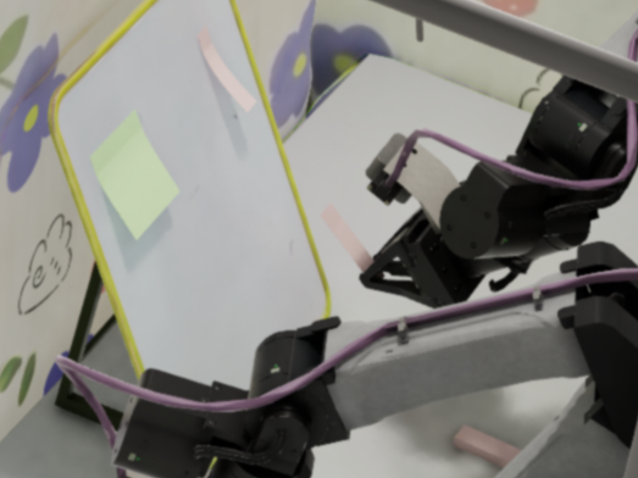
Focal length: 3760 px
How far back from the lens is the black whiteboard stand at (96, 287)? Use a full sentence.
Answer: The distance between the lens and the black whiteboard stand at (96, 287) is 2.95 m.
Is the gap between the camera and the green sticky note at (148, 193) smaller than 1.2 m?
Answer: No
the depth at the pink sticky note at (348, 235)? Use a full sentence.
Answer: Looking through the camera, the pink sticky note at (348, 235) is about 3.04 m away.
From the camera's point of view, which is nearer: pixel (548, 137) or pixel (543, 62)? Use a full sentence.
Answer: Of pixel (548, 137) and pixel (543, 62), the one in front from the camera's view is pixel (543, 62).
